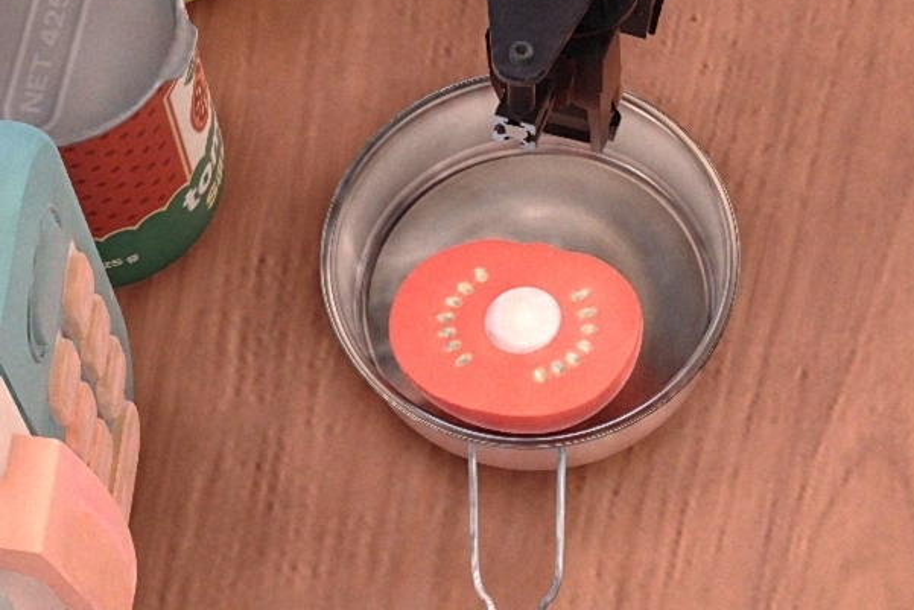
depth from camera for the tomato at (470,314)
(a) 154.4 cm
(b) 100.3 cm
(b)
Jaw opening for the tomato at (470,314)?
(a) 6.1 cm
(b) 2.8 cm
(a)
